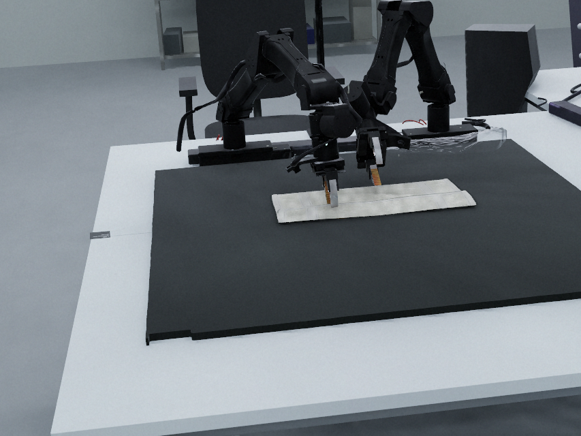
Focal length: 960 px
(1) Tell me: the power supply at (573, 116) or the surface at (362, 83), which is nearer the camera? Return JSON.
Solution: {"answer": "surface at (362, 83)"}
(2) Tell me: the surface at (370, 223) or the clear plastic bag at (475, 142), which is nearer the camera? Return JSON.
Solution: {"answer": "surface at (370, 223)"}
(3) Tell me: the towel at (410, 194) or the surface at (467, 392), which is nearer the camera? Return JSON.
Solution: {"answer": "surface at (467, 392)"}
